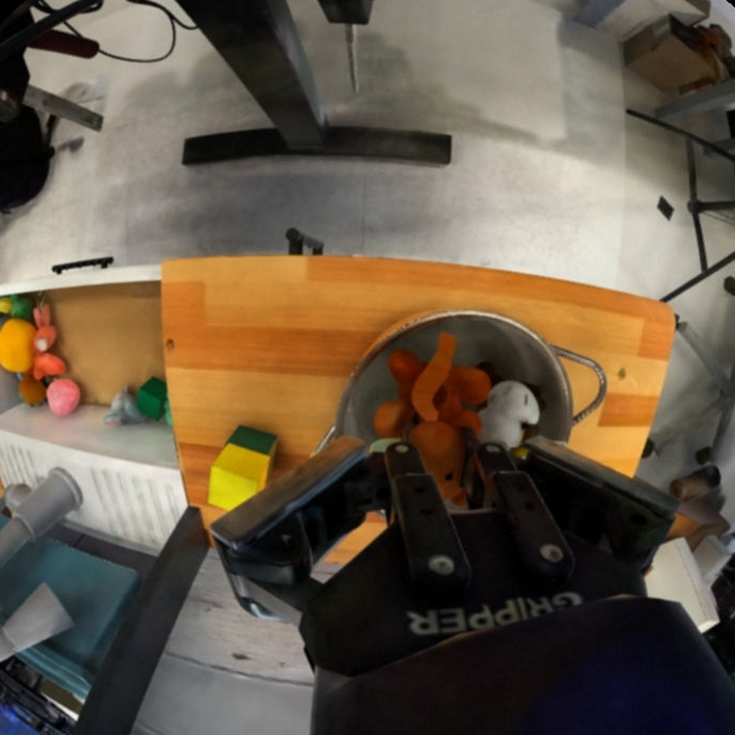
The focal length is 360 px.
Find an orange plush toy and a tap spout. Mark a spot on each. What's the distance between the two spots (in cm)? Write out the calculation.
Orange plush toy: at (462, 383), depth ≈ 15.2 cm
Tap spout: at (47, 607), depth ≈ 13.1 cm
Offset in the image plane ≈ 29.6 cm
Depth offset = 15.2 - 13.1 = 2.1 cm
Distance = sqrt(offset in the image plane^2 + depth offset^2) = sqrt(29.6^2 + 2.1^2) = 29.7 cm
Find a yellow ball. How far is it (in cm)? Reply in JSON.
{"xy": [23, 334], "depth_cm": 26.4}
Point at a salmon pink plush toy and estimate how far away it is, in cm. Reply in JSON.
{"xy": [45, 363], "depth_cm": 28.8}
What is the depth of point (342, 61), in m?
0.587
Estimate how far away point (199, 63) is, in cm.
56.1
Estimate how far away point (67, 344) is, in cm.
31.0
